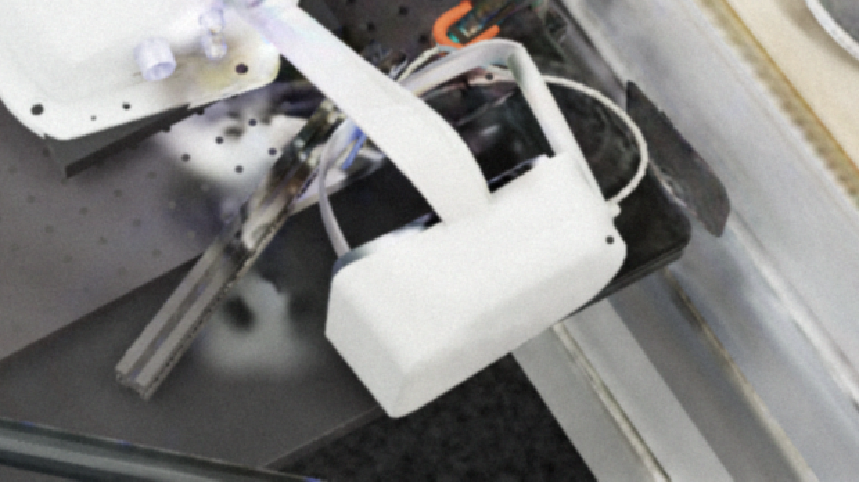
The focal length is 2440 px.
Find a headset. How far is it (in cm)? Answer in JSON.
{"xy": [424, 291], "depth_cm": 143.3}
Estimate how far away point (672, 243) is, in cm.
154.4
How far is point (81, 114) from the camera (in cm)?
154.6
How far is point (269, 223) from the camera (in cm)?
153.0
